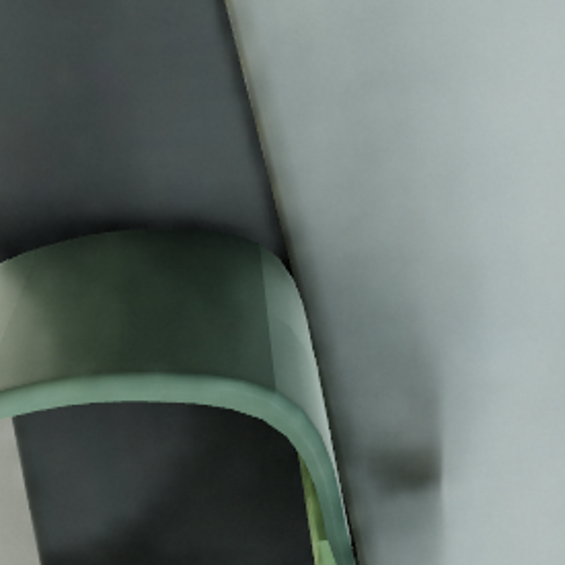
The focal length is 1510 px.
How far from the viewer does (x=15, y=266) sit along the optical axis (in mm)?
96

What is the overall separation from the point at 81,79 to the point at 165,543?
37 millimetres

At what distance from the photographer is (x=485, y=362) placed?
0.102 meters

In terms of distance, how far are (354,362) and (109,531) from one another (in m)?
0.024

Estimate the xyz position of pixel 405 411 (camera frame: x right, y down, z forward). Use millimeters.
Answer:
(8, 9, 103)

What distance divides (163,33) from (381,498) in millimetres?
37

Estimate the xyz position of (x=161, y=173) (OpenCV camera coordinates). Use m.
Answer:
(-0.008, -0.007, 0.096)

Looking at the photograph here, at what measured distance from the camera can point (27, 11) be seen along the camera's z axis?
90mm

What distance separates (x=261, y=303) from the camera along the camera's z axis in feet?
0.291

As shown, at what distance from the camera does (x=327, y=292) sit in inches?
3.86

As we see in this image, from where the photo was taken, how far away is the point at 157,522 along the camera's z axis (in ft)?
0.365

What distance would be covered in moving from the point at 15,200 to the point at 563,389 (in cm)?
3.9

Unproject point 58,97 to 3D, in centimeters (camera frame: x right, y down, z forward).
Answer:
(-1.4, -1.2, 9.3)

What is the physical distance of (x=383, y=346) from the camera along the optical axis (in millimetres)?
101

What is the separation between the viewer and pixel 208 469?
0.356ft

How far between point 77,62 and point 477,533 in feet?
0.145

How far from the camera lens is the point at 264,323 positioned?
0.283 ft
